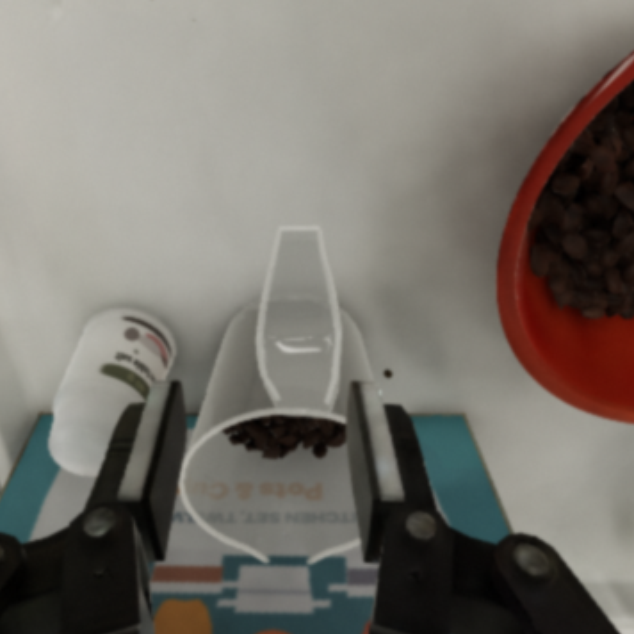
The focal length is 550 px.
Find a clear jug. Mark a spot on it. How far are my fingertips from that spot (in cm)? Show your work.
Where the fingertips would meet: at (265, 401), depth: about 14.6 cm
Clear jug: at (273, 374), depth: about 16.8 cm
Ahead = object depth - fingertip depth = 16.8 - 14.6 = 2.2 cm
Right of the fingertips: about 0.2 cm
Down from the fingertips: about -0.3 cm
Total distance = sqrt(ahead^2 + right^2 + down^2) = sqrt(2.2^2 + 0.2^2 + (-0.3)^2) = 2.2 cm
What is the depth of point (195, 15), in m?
0.197
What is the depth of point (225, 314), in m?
0.265
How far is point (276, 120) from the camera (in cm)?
21.6
